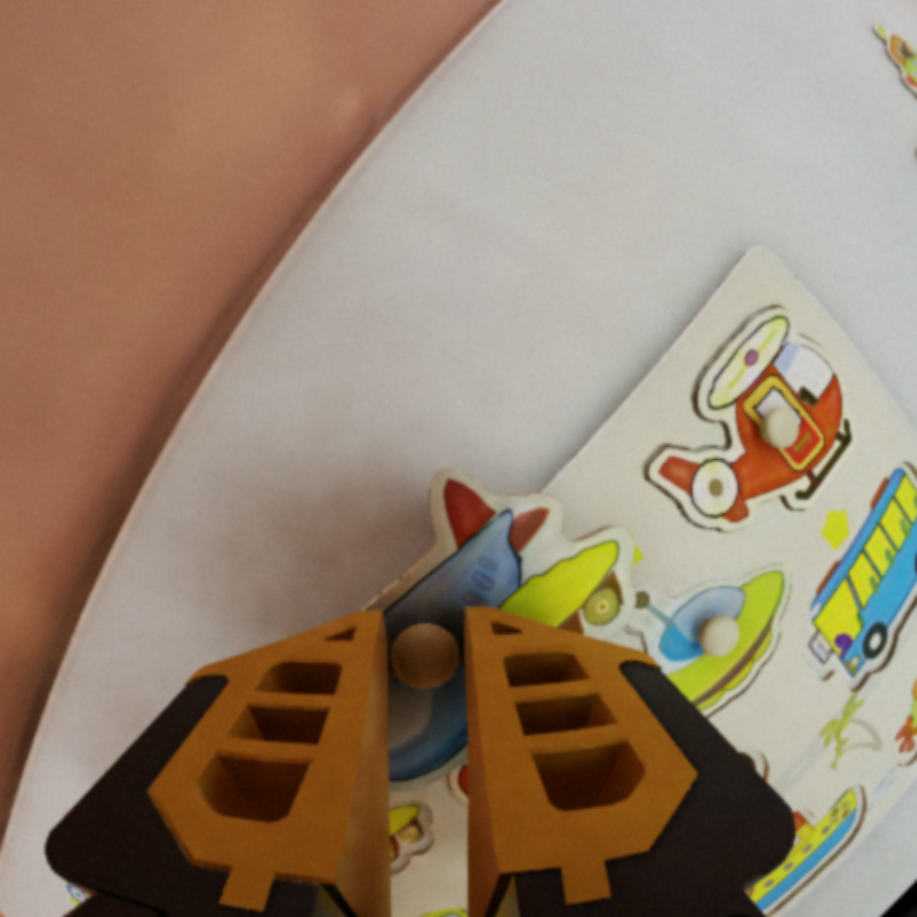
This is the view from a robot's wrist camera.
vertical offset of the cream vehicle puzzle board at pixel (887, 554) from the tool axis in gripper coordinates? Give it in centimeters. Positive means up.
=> -1.8
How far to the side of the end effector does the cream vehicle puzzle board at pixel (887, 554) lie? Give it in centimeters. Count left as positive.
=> -16.8
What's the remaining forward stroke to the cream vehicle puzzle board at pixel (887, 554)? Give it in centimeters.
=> 2.6
